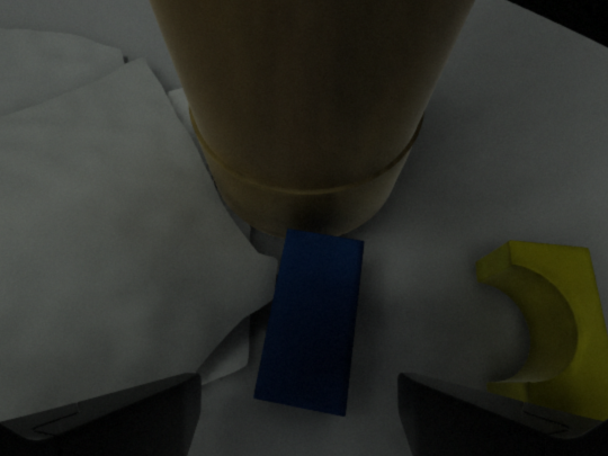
In this image, the depth of pixel (297,26) is roughly 7.0 cm.
In this image, the depth of pixel (294,29) is roughly 7.1 cm.
In this image, the depth of the blue block @ (310,352) is roughly 12.5 cm.
In this image, the depth of pixel (485,141) is roughly 19.7 cm.
In this image, the depth of pixel (179,216) is roughly 14.9 cm.
